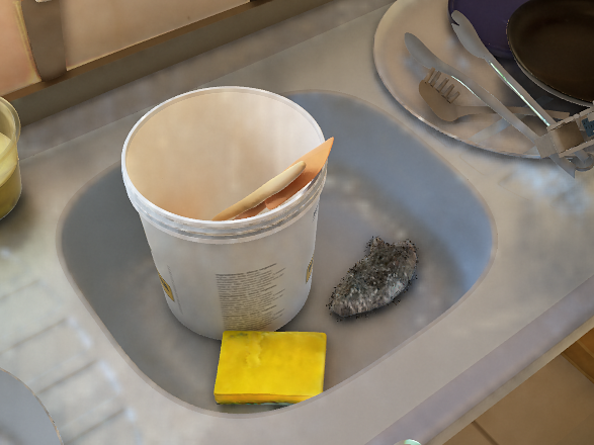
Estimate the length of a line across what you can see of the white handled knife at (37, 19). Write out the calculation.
Real span ≈ 3.4 cm
Edges: (24, 21), (60, 18)
Span in the image = √((60 - 24)² + (21 - 18)²) = 36 px
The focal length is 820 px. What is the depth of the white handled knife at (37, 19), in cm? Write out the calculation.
Distance from the camera = focal length · real span / span in the image = 820 · 3.4 / 36 = 77.4 cm
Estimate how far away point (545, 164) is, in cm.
87.7
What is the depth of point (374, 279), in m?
0.88
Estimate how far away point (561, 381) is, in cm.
177.6
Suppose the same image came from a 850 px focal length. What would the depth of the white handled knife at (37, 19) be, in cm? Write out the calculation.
Distance from the camera = focal length · real span / span in the image = 850 · 3.4 / 36 = 80.3 cm
